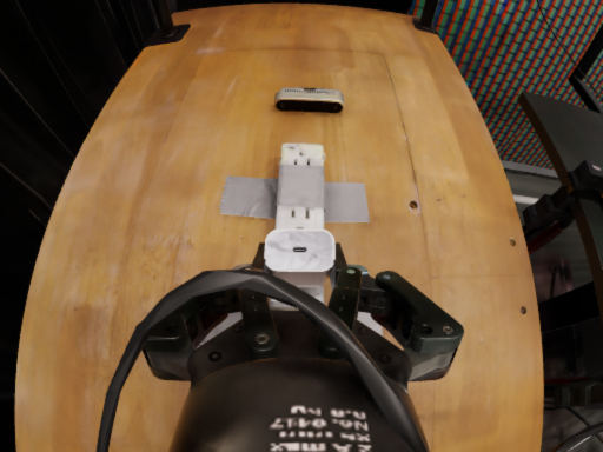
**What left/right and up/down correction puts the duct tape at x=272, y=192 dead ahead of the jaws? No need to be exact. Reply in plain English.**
Move 3 cm left and 2 cm up.

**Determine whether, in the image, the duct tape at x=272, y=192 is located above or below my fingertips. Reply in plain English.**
In the image, the duct tape at x=272, y=192 is above the fingertips.

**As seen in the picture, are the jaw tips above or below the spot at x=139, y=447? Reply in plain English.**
In the picture, the jaw tips are above the spot at x=139, y=447.

